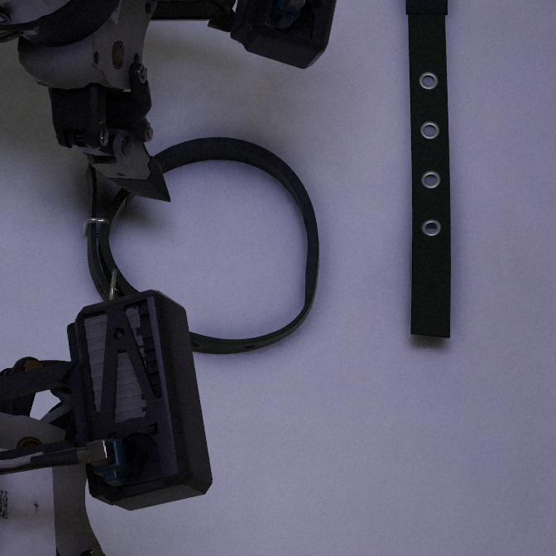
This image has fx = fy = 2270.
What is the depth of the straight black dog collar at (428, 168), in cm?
113.5
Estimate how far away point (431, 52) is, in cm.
116.6
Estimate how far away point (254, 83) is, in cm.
116.9
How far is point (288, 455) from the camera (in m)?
1.11
